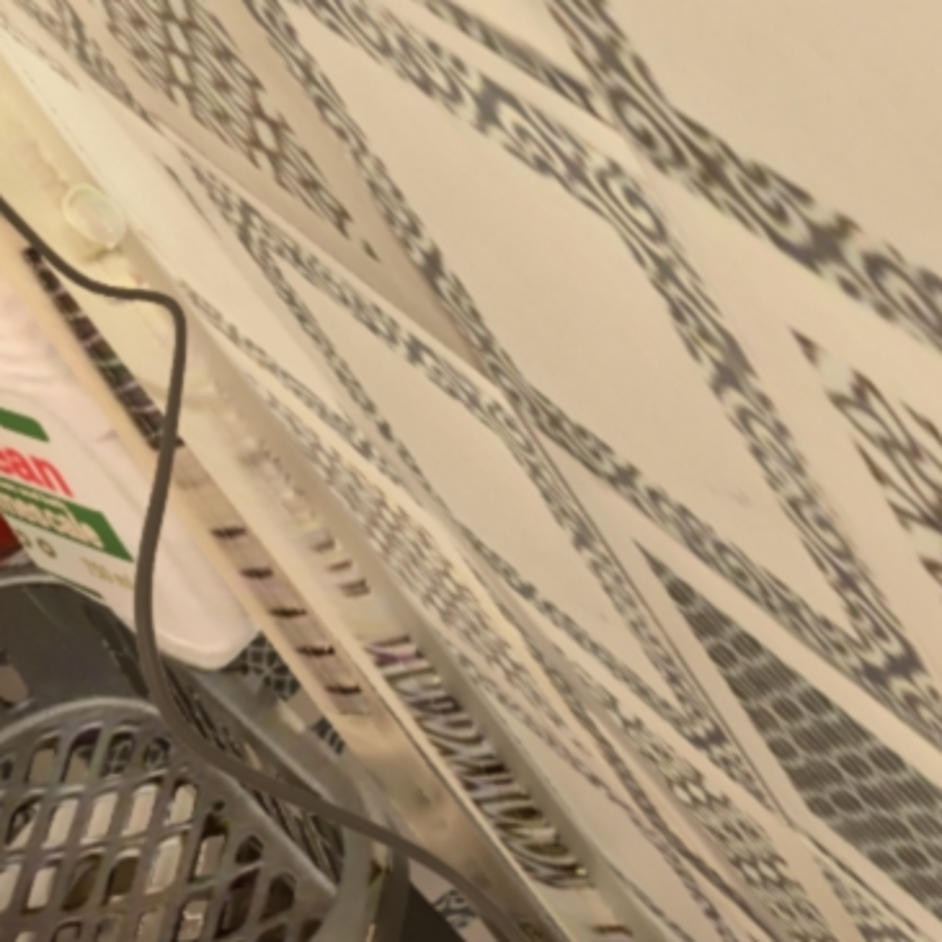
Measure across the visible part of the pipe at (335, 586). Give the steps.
Real size ≈ 2.3 cm
Opposite edges: (310, 606), (374, 557)
Size in the image = sqrt((374 - 310)^2 + (606 - 557)^2) = 81 px
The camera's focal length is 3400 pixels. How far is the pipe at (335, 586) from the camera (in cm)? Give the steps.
Depth = focal length * real size / size in the image = 3400 * 2.3 / 81 = 96.5 cm
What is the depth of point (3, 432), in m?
1.111
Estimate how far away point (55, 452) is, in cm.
109.9
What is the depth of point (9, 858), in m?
1.257
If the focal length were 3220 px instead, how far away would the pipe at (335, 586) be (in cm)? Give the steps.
Depth = focal length * real size / size in the image = 3220 * 2.3 / 81 = 91.4 cm
